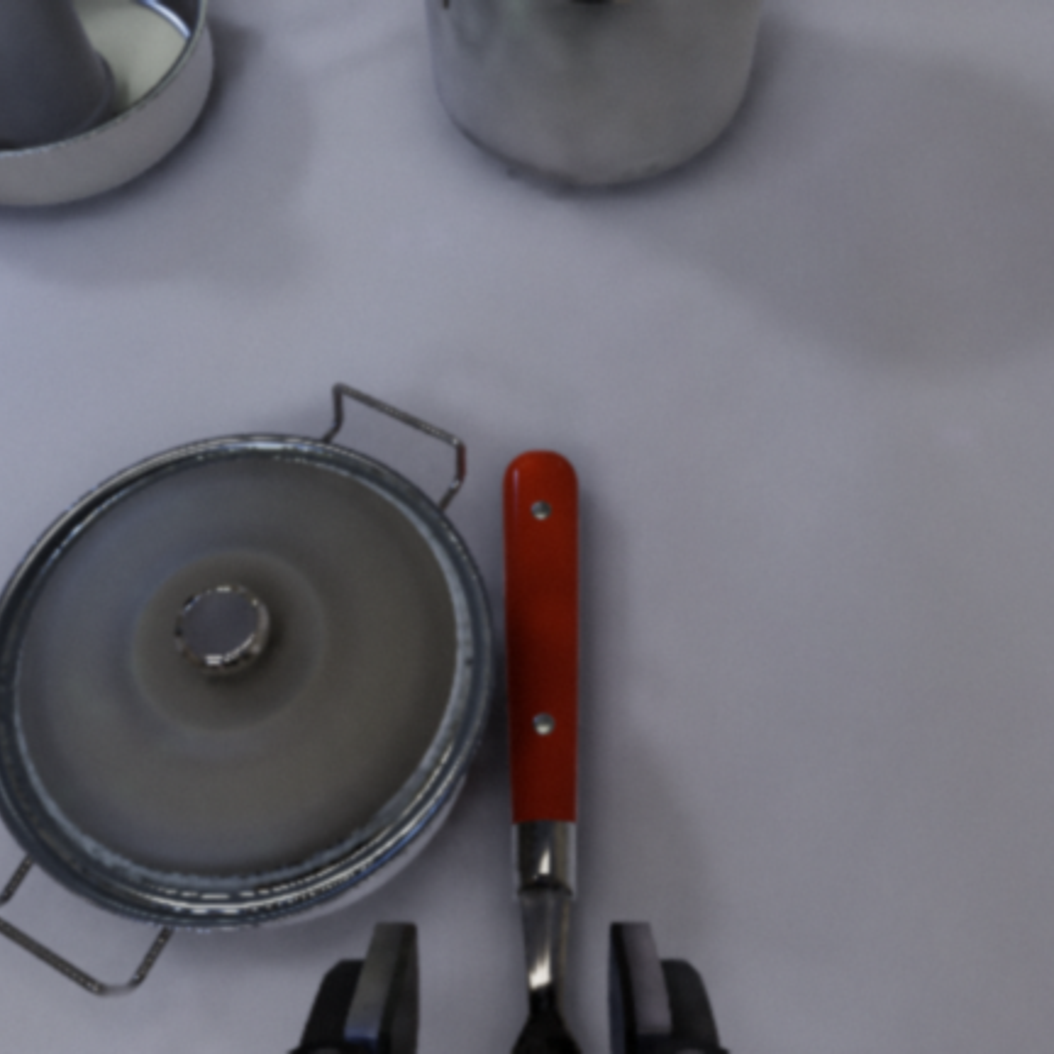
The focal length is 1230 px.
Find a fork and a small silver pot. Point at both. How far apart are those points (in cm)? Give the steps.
Fork: pixel (542, 818), depth ≈ 24.9 cm
Small silver pot: pixel (296, 911), depth ≈ 21.6 cm
Offset in the image plane ≈ 4.4 cm
Depth offset = 24.9 - 21.6 = 3.3 cm
Total distance = √(offset in the image plane² + depth offset²) = √(4.4² + 3.3²) = 5.5 cm
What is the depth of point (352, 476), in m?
0.250
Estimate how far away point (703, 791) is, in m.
0.263
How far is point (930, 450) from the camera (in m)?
0.299
